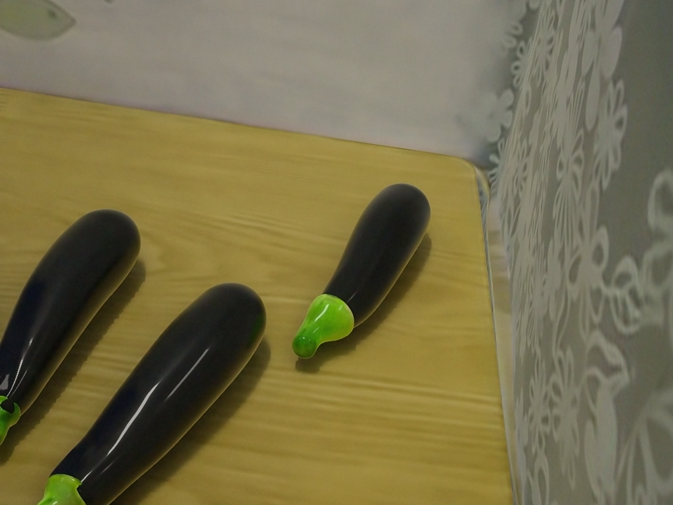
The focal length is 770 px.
Operator: Check which of the surface at <26, 92> and the surface at <116, 248> is farther from the camera.
Robot: surface at <26, 92>
Operator: Check which of the dark purple eggplant at <355, 297> and the surface at <230, 464> is farther from the camera.
Robot: dark purple eggplant at <355, 297>
Operator: Check which of the surface at <480, 469> and the surface at <441, 254> is farther from the camera.
Robot: surface at <441, 254>
